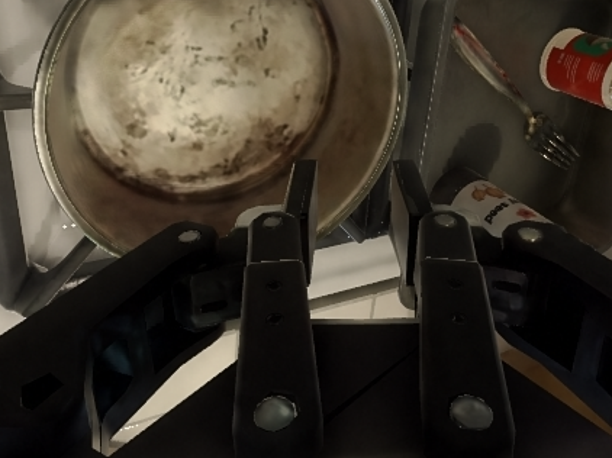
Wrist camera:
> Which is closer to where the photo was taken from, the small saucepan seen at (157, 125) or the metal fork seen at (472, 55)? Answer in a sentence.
It's the small saucepan.
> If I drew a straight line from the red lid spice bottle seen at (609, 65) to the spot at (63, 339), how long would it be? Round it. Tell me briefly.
0.33 meters or so.
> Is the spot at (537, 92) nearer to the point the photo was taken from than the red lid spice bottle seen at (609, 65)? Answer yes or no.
no
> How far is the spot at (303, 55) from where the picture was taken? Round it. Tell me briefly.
Roughly 0.27 meters.
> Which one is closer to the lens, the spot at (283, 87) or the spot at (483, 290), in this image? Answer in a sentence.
The closer one is the spot at (483, 290).
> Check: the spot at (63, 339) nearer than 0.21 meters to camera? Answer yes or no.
yes
